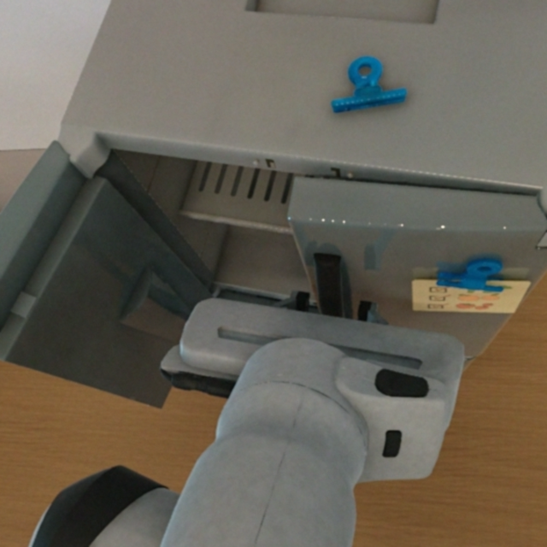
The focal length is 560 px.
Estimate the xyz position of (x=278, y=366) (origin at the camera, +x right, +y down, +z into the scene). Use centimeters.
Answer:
(0.3, 5.4, 32.5)

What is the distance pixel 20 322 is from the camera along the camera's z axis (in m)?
0.411

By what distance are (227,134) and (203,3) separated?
0.126 metres

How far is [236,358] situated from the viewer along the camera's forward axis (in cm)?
37.4

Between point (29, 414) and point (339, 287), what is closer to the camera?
point (339, 287)

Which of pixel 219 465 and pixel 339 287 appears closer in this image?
pixel 219 465

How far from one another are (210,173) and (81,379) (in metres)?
0.258

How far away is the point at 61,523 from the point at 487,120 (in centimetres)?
35.5

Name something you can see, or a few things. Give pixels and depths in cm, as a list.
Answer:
- blue clip magnet (364, 86): 39.3 cm

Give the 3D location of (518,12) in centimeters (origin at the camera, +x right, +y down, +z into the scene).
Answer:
(17.3, -18.4, 39.5)

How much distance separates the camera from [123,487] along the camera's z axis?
0.328 meters

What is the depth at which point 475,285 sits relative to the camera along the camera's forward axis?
0.412 meters

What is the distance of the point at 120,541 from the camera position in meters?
0.302

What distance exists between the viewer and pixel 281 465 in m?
0.257

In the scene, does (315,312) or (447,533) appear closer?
(315,312)

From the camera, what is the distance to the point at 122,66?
43.9 cm

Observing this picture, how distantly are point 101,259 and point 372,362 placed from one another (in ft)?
0.816

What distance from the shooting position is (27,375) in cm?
99.1
